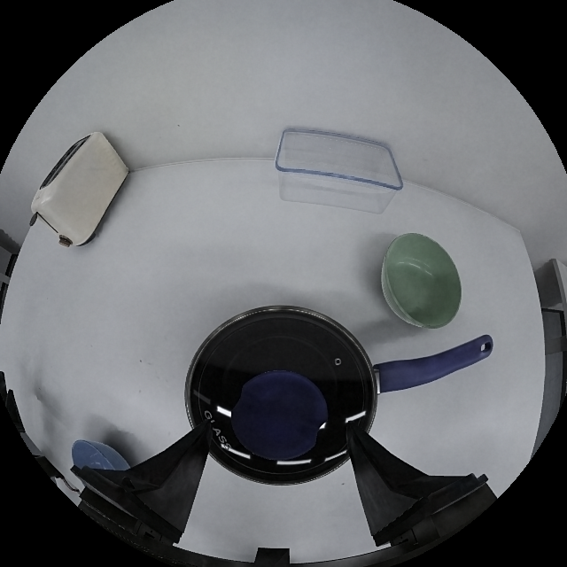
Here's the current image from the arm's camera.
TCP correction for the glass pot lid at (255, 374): 19 mm to the left and 8 mm up
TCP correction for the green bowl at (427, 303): 221 mm to the right and 28 mm up
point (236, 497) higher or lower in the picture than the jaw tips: lower
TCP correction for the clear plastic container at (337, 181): 79 mm to the right and 200 mm up
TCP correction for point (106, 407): 285 mm to the left and 132 mm down
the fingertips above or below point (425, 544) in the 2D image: above
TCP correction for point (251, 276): 42 mm to the left and 62 mm up
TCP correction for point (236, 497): 62 mm to the left and 221 mm down
